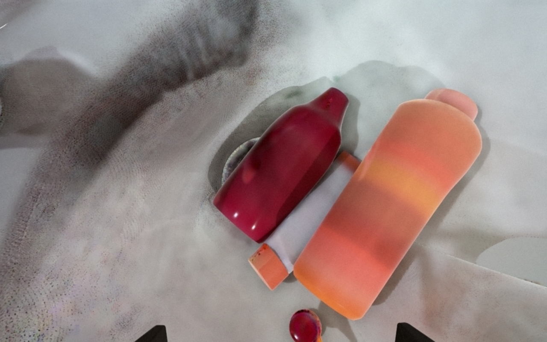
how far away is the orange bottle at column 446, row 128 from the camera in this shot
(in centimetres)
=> 23.9 centimetres
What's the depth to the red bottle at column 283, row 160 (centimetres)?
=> 29.6 centimetres
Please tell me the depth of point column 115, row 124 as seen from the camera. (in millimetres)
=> 217 millimetres
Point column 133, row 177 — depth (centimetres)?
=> 27.2 centimetres
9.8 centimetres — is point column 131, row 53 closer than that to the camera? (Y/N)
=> N
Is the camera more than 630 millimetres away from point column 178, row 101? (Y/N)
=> N
